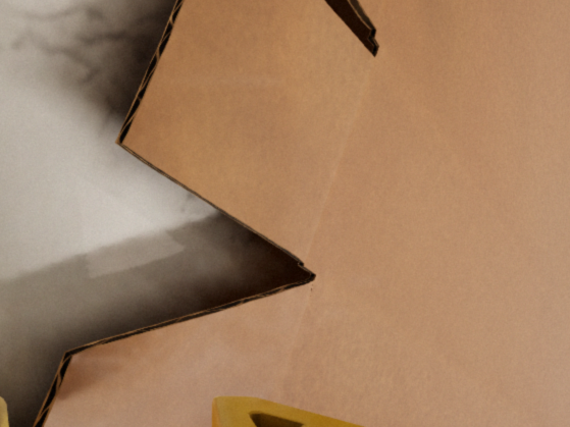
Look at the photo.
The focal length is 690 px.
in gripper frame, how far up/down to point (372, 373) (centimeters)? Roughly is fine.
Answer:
down by 3
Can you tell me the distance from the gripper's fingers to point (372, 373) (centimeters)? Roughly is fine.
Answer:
8
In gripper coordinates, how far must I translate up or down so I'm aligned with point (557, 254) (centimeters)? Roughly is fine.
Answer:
down by 6
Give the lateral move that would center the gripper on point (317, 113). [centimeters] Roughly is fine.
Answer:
right by 3
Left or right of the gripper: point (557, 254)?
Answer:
right
